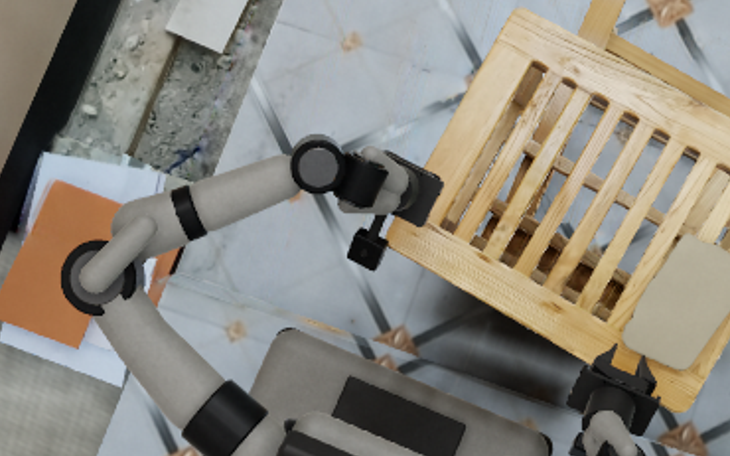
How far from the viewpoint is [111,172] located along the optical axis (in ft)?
8.55

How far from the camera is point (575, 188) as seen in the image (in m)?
2.00

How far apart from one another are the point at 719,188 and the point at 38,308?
3.733 ft

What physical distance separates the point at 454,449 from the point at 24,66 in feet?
2.98

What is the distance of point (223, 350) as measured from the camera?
8.292ft

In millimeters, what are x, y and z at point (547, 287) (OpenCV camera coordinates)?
(245, 79, 1995)

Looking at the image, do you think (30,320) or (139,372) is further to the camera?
(30,320)

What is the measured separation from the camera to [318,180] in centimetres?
172.3

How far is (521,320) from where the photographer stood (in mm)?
1996

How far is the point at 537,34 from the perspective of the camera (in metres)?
2.02

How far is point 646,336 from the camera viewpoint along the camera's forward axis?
1.97 metres

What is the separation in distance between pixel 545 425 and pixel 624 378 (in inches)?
27.52

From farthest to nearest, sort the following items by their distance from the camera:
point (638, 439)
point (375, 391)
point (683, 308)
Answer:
1. point (638, 439)
2. point (375, 391)
3. point (683, 308)

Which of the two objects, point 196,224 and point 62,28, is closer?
point 196,224

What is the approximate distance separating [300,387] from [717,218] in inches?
28.20

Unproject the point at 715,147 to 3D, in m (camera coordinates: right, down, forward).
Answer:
(0.467, -0.108, 1.979)

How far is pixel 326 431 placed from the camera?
1800mm
